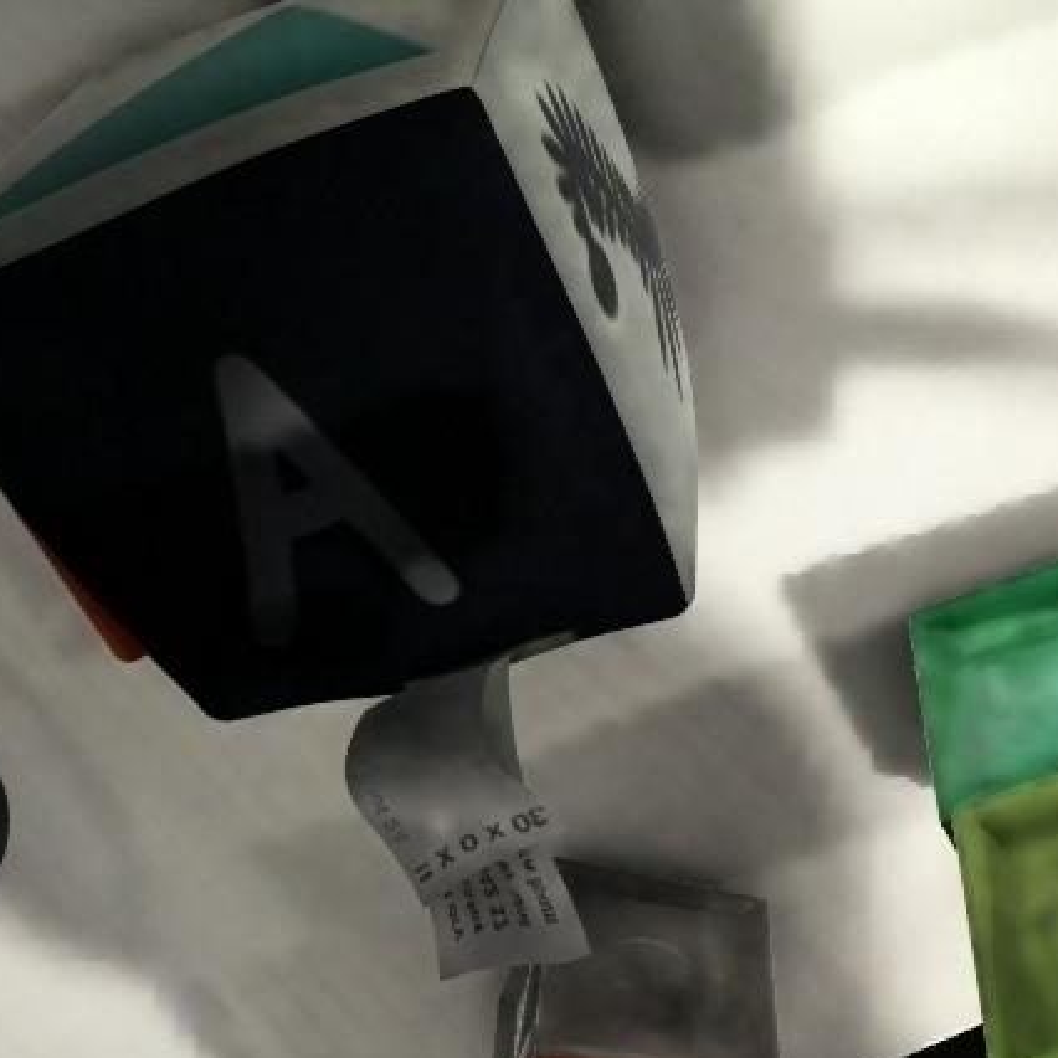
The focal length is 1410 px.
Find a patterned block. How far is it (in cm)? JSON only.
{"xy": [227, 306], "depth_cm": 15.8}
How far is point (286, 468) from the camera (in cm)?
16.9
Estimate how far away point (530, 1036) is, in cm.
30.5
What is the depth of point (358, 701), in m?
0.298
